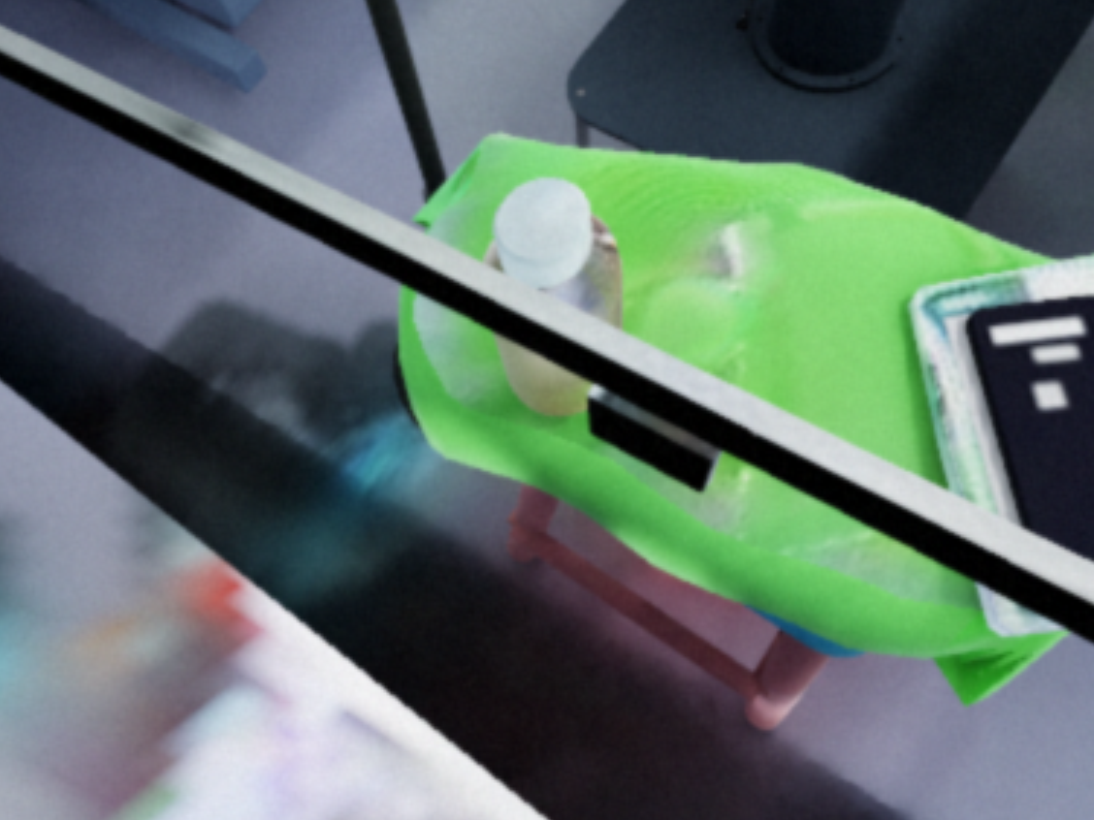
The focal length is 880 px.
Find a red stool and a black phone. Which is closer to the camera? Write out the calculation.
Red stool: pixel (775, 673), depth ≈ 89.5 cm
Black phone: pixel (1092, 478), depth ≈ 47.8 cm
Comparison: 47.8 < 89.5
Closer to the camera: black phone
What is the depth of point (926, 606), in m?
0.505
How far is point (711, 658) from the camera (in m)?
0.982
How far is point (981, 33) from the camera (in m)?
1.117
